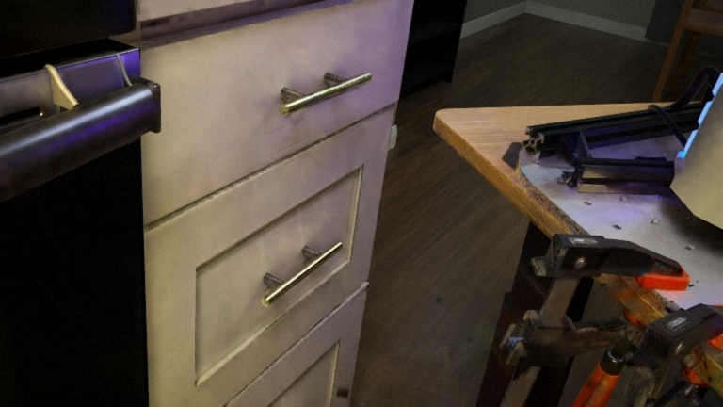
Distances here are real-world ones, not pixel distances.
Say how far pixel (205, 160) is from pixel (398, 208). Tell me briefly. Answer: Roughly 154.7 centimeters.
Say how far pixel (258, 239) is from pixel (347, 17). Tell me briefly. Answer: Roughly 25.8 centimeters.
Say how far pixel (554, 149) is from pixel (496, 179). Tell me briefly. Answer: Roughly 6.5 centimeters.
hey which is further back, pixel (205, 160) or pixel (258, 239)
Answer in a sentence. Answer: The more distant is pixel (258, 239).
